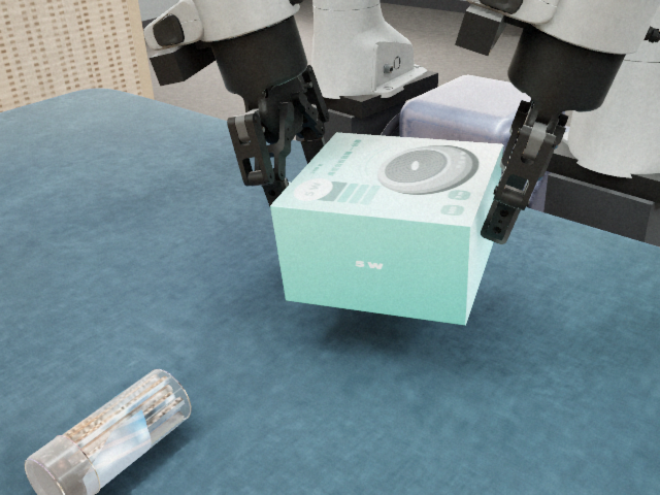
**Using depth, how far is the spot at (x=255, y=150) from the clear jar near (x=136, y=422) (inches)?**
9.1

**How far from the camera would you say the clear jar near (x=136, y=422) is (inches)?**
21.0

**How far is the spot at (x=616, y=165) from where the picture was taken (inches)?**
35.8

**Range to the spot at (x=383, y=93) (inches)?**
47.8

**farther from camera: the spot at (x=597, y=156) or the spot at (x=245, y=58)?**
spot at (x=597, y=156)

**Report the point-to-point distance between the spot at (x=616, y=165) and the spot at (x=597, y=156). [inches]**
1.0

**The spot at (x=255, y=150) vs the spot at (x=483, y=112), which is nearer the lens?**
spot at (x=255, y=150)

